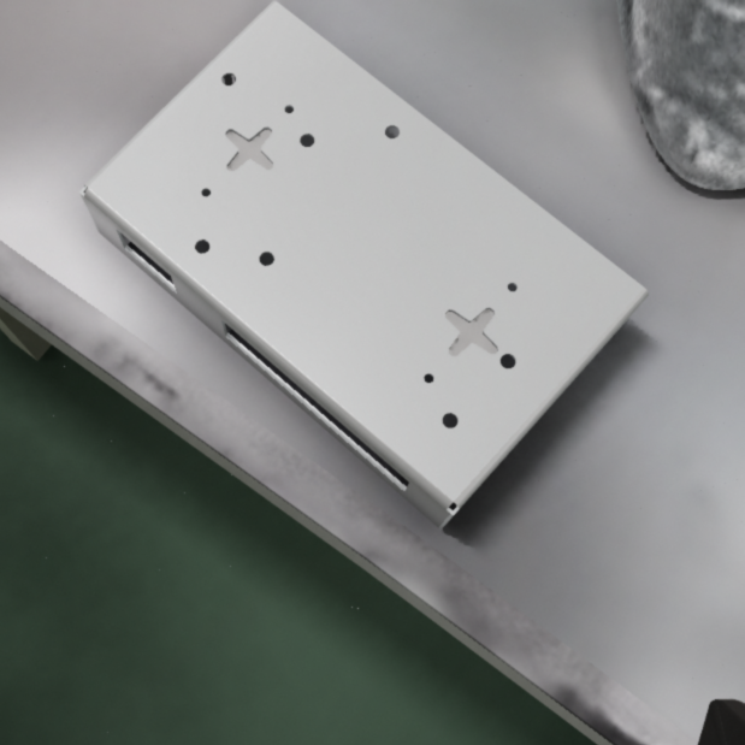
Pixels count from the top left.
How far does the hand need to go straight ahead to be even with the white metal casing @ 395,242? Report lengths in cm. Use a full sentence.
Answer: Counting only the direction the gripper points, the white metal casing @ 395,242 is ahead of the jaw tips by 17.1 centimetres.
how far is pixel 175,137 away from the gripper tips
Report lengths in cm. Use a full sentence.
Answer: The distance from the fingertips to pixel 175,137 is 19.9 centimetres.
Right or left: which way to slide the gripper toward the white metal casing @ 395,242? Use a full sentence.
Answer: To reach the white metal casing @ 395,242, the hand has to go right.
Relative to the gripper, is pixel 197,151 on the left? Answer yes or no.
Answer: yes
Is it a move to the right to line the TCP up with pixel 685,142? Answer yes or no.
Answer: yes
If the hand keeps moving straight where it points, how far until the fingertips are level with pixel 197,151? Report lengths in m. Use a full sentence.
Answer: Pixel 197,151 lies ahead of the gripper tips, along the gripper axis, by 0.189 metres.
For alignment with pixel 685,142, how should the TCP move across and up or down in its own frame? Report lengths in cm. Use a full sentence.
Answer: To line the gripper up with pixel 685,142 in its own frame, it should move 10.5 centimetres right and 2.9 centimetres up.
